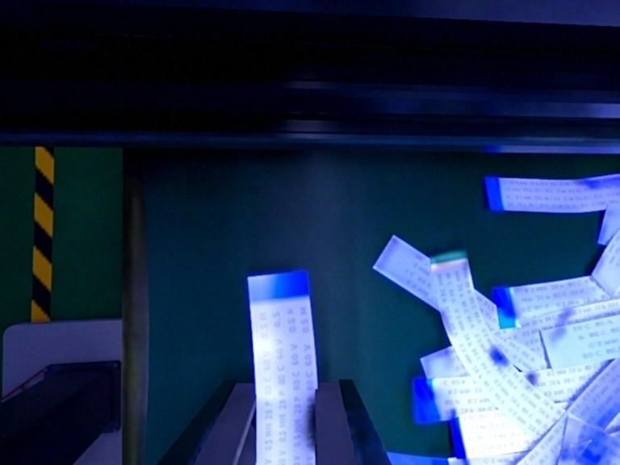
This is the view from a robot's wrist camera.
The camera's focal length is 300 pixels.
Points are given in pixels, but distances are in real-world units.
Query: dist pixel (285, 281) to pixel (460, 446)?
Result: about 10.5cm
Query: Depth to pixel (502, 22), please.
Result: about 5.4cm
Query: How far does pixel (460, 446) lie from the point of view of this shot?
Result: about 12.2cm
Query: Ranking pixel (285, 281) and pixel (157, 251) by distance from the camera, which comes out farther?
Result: pixel (157, 251)
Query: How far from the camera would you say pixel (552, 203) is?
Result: about 13.3cm
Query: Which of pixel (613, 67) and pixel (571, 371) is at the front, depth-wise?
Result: pixel (613, 67)
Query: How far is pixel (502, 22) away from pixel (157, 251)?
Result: about 12.2cm
